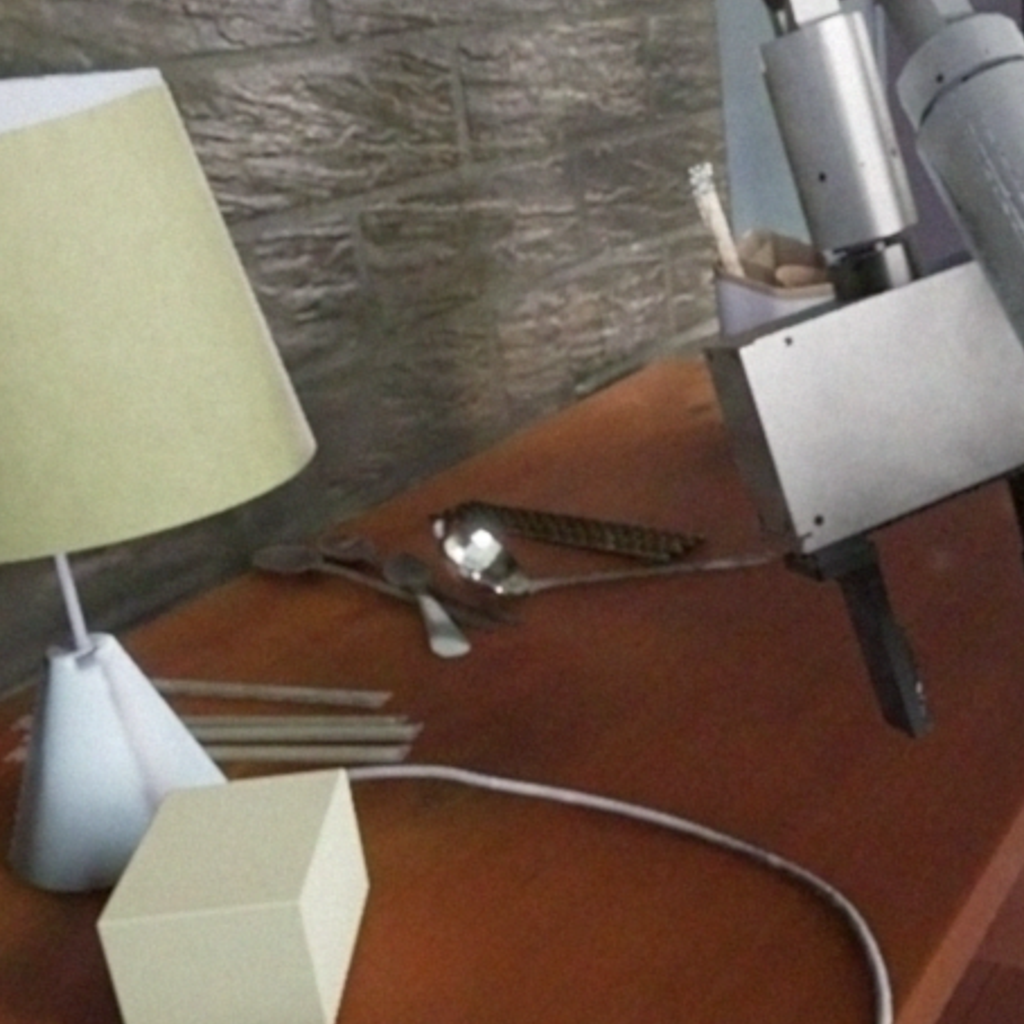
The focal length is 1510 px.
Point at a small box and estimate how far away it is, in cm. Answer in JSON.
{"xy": [206, 871], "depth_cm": 57.6}
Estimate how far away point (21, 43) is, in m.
0.880
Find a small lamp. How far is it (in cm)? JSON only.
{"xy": [25, 301], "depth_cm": 56.7}
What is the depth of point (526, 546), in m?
1.057
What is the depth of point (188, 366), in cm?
60.8
